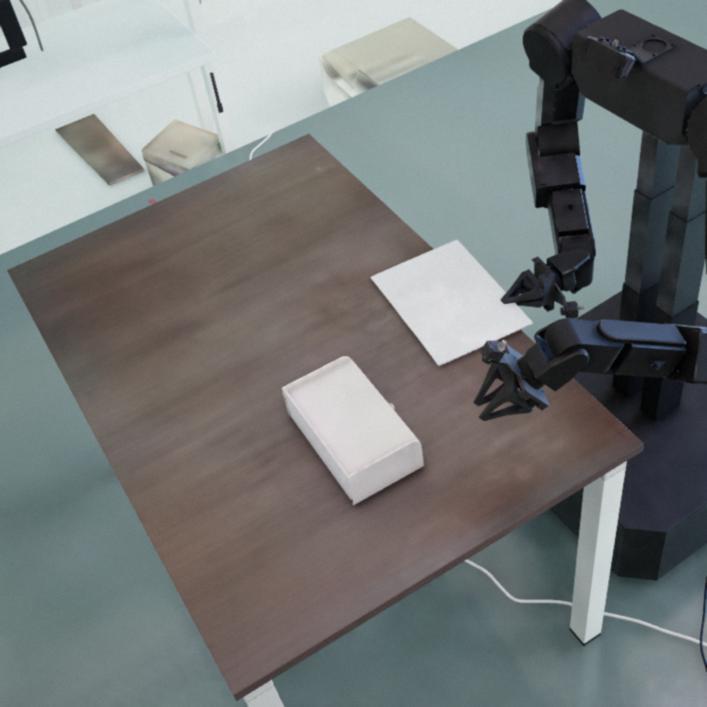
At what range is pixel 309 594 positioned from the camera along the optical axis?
61.30 inches

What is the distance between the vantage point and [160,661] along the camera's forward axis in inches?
91.49

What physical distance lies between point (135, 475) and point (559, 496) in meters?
0.753

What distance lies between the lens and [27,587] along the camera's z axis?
8.240 ft

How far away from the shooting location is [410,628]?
2300 mm

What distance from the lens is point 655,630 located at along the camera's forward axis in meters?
2.220

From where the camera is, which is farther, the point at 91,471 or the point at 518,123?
the point at 518,123

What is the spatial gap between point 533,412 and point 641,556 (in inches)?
26.07

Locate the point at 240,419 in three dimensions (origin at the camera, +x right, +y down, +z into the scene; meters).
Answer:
(-0.212, 0.123, 1.824)

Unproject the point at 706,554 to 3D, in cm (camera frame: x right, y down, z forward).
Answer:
(84.6, 48.2, 233.1)

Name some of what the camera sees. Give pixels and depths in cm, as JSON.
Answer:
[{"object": "thin rectangular slab", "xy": [427, 297], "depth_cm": 197.3}, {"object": "white drawer box", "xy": [371, 435], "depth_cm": 166.9}]

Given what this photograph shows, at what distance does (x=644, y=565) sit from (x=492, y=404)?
93.8cm

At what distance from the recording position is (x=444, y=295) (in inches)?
77.66

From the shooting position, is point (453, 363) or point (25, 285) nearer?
point (453, 363)

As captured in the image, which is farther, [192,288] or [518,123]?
[518,123]

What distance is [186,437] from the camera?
1.810 m

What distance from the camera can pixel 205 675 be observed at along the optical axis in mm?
2285

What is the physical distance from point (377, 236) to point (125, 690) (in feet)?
3.981
